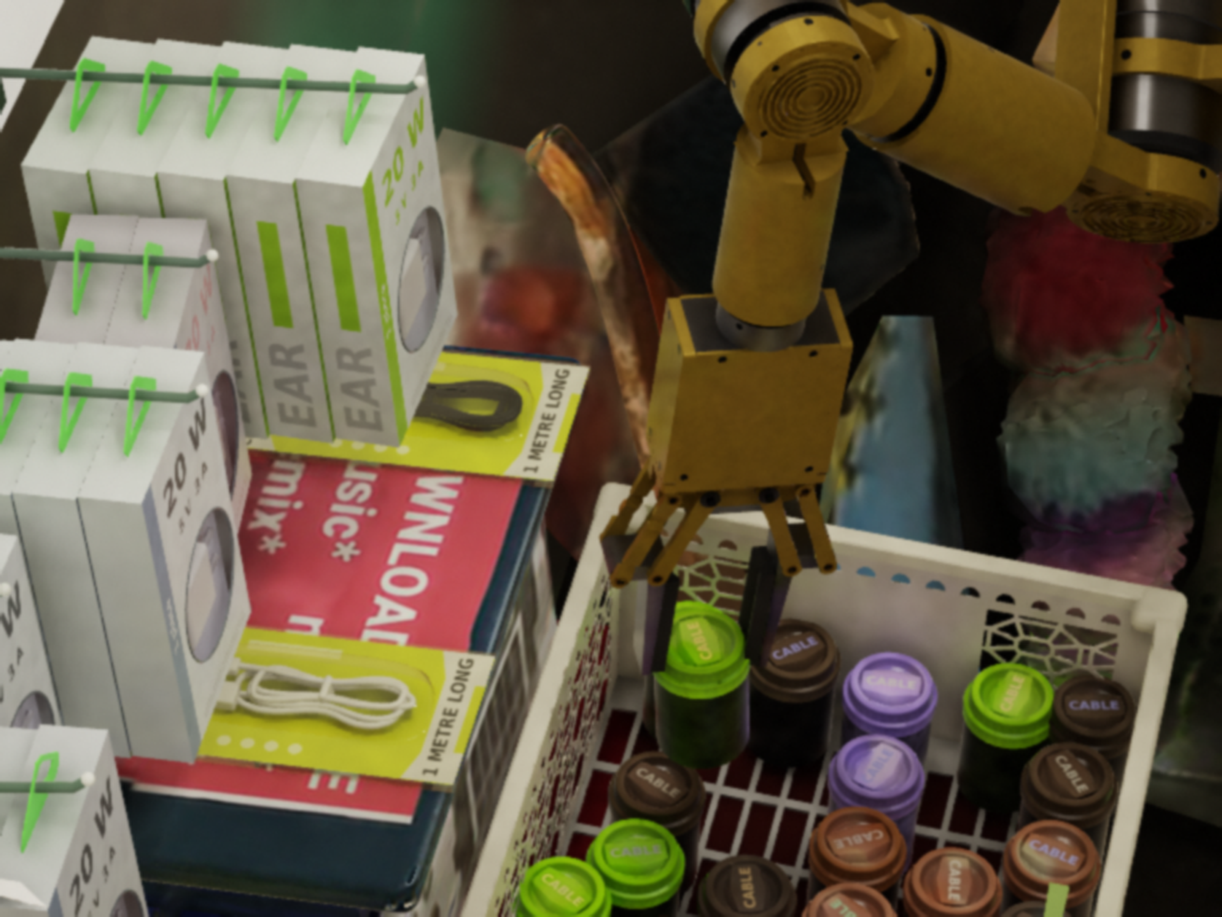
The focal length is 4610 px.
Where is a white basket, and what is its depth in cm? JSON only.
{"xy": [883, 607], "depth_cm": 248.4}
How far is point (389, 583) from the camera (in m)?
2.315
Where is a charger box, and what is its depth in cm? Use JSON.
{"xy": [46, 483], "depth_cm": 198.7}
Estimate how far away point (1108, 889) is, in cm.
229.5
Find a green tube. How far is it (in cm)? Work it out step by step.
Location: (718, 694)
Edge pixels: (700, 768), (703, 608)
Size in the image = √((703 - 700)² + (768 - 608)²) = 160 px
True size ≈ 8.4 cm
Distance from the camera = focal length · true size / size in the image = 4610 · 8.4 / 160 = 242.0 cm
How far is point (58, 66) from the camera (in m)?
2.382
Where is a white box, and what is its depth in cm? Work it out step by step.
Location: (285, 274)
Edge pixels: (273, 434), (294, 44)
Size in the image = √((294 - 273)² + (434 - 44)²) = 391 px
True size ≈ 19.1 cm
Distance from the camera = focal length · true size / size in the image = 4610 · 19.1 / 391 = 225.2 cm
